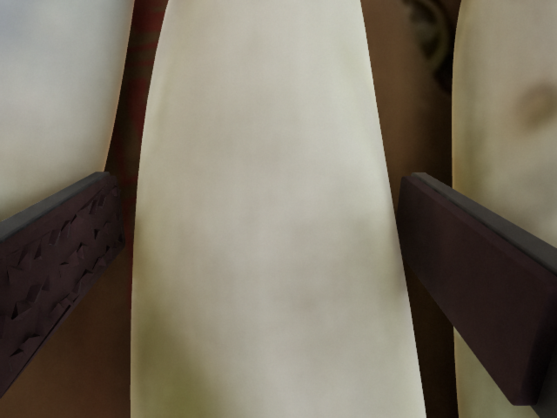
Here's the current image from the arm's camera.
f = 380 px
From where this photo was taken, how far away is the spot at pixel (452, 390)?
Close to 0.115m.

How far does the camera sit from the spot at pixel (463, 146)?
Its depth is about 0.108m.

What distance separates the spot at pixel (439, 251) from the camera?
Roughly 0.075m from the viewpoint.

